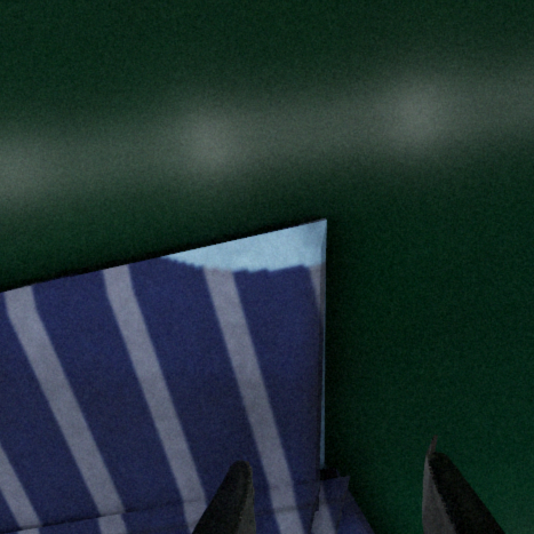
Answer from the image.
What's the horizontal offset of the surface at (89, 372) from the tool tip in this view in inches? Maybe 2.6 inches to the left.
Report the surface at (296, 205)'s offset above or below the gripper's aim line in the gripper's own frame. Use inches. 1.6 inches up in the tool frame.
left or right of the gripper, the surface at (221, 263)? Should be left.
